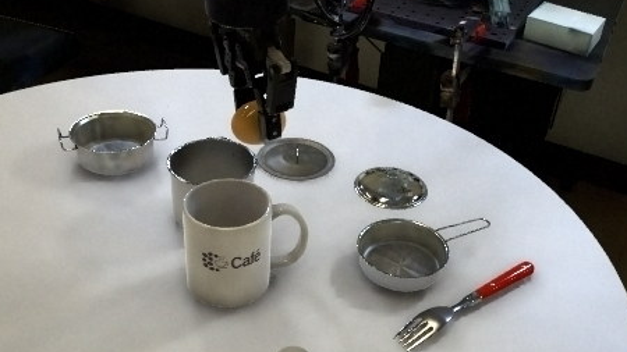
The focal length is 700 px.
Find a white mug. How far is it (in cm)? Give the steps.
Location: (237, 224)
Edges: (185, 245), (309, 237)
Size in the image = √((309 - 185)² + (245 - 237)²) = 124 px
Physical size ≈ 12.1 cm
Distance = focal length × physical size / size in the image = 700 × 12.1 / 124 = 68.3 cm
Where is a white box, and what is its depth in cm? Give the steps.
Location: (556, 31)
Edges: (527, 18), (599, 38)
Size in the image = √((599 - 527)² + (38 - 18)²) = 75 px
Physical size ≈ 12.4 cm
Distance = focal length × physical size / size in the image = 700 × 12.4 / 75 = 115.7 cm
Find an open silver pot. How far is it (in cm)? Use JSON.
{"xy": [110, 134], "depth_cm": 89.6}
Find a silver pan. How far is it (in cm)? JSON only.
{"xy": [399, 269], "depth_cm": 75.4}
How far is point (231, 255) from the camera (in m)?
0.642
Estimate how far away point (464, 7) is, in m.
1.180
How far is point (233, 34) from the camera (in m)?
0.653
